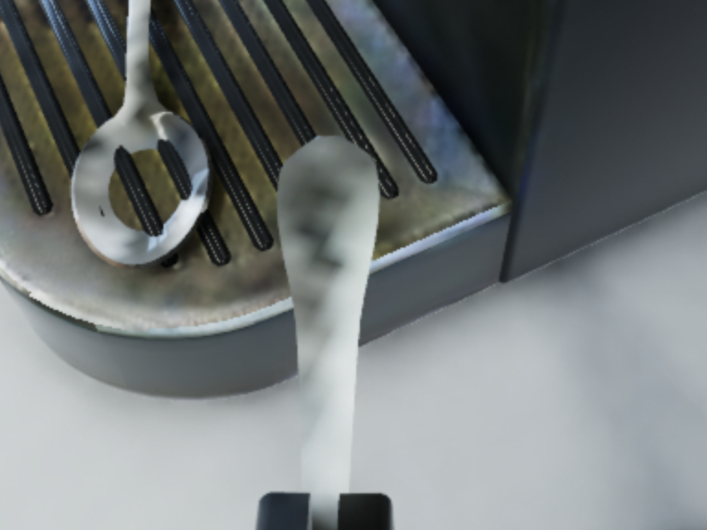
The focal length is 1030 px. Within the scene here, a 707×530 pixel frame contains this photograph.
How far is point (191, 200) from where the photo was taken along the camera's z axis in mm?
241

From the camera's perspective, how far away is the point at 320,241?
0.564ft

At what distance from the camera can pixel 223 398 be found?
0.261 m

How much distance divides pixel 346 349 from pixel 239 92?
4.56 inches

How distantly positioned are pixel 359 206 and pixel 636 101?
8.5 cm

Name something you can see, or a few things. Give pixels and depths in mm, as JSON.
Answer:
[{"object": "metal spoon", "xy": [125, 252], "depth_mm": 233}]

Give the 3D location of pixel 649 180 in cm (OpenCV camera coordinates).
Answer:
(7.6, -2.2, 26.4)

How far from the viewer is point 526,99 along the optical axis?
0.212 m

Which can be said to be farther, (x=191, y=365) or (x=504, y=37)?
(x=191, y=365)

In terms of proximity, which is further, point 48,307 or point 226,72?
point 226,72

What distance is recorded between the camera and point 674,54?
21.8 centimetres

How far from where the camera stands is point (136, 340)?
23.2 cm

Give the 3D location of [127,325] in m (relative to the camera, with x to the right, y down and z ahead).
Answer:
(-0.050, 0.013, 0.228)

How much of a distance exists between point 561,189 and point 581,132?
0.021 meters

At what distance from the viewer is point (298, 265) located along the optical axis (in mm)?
170

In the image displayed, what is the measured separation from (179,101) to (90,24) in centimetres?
3.7

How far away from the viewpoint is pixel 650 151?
251 mm

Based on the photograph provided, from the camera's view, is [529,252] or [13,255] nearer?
[13,255]
